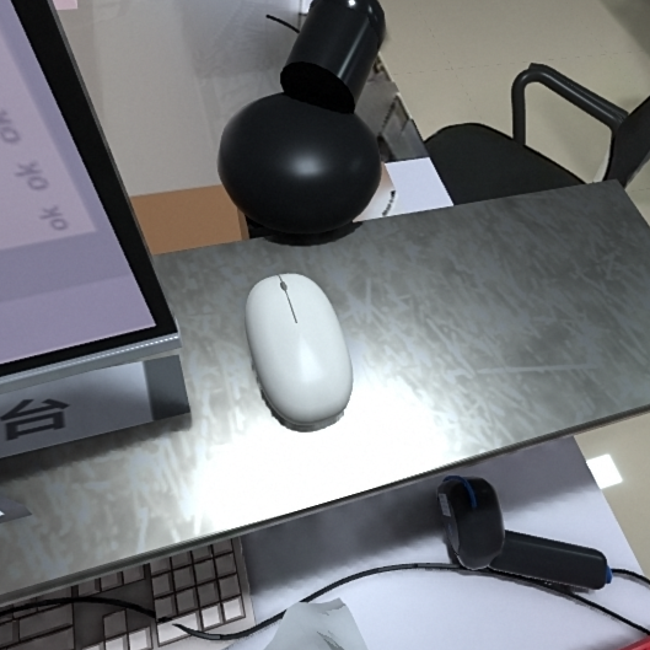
quick check: the black office chair at (471, 166) or the black handheld barcode scanner at (477, 517) closer to cam? -> black handheld barcode scanner
What distance separates the black stand at (289, 170) from the camera, in meters? Just the number. -> 0.340
how far away is pixel (66, 90) from the camera in this shot
(in meters) Just the number. -> 0.143
Depth estimate for pixel (310, 62), please. (in meters) Just the number. -> 0.342
